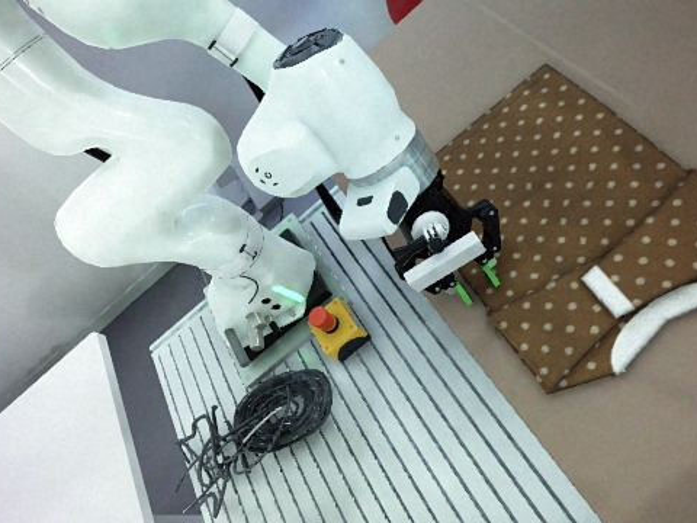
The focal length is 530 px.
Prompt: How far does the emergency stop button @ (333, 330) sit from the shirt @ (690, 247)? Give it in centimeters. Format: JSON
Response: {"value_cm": 49.7}

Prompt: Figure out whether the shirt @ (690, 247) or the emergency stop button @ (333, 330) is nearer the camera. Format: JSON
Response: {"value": "shirt"}

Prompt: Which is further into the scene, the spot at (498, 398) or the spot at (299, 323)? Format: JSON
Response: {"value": "spot at (299, 323)"}

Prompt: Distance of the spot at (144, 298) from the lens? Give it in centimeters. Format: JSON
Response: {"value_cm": 230.2}

